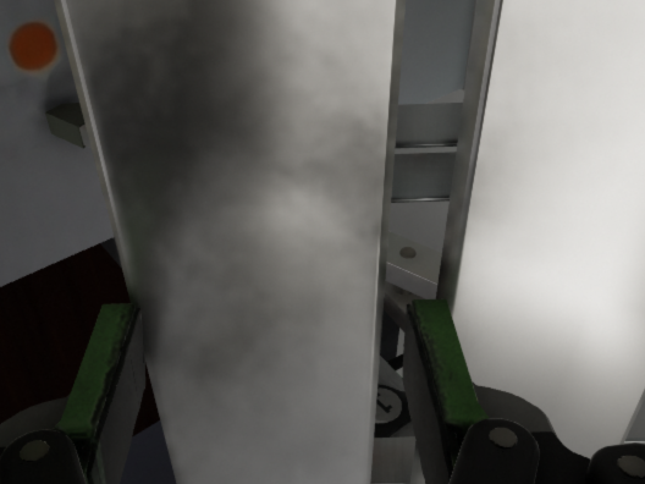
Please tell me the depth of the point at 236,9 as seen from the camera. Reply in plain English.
Around 4.3 in.
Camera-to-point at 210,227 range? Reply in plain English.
It's 5.4 in away.
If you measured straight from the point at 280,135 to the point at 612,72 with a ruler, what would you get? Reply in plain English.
It's about 2.2 in.
